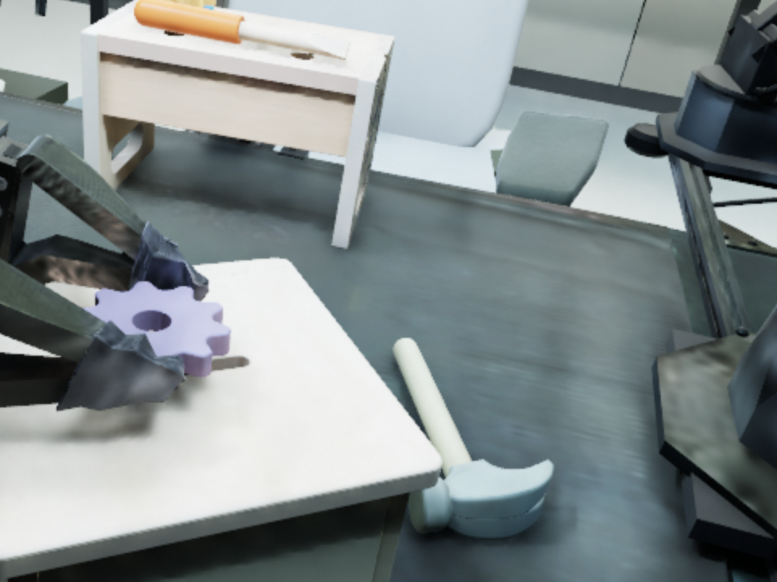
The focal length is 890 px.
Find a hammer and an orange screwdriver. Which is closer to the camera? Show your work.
Hammer: at (461, 495), depth ≈ 41.4 cm
Orange screwdriver: at (235, 31), depth ≈ 61.5 cm
Comparison: 41.4 < 61.5
Answer: hammer
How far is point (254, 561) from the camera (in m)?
0.30
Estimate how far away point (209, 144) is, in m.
0.81
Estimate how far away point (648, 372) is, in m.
0.57
